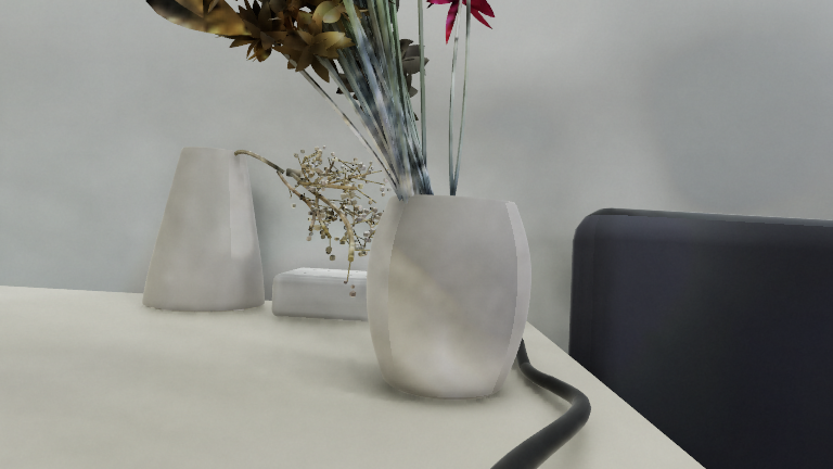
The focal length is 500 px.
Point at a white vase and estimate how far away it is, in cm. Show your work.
Position in the image: (420, 295)
Edge pixels: (444, 399), (452, 195)
Size in pixels = √((452 − 444)² + (399 − 195)²) = 204 px
Actual size ≈ 8.0 cm
Distance from the camera = focal length × actual size ÷ size in pixels = 500 × 8.0 ÷ 204 = 19.6 cm
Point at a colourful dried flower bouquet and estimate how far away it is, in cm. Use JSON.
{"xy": [314, 39], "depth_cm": 18.2}
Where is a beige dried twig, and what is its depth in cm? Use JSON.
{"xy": [349, 235], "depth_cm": 29.0}
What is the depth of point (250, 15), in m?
0.181
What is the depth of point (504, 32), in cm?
44.9
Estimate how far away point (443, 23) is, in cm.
45.0
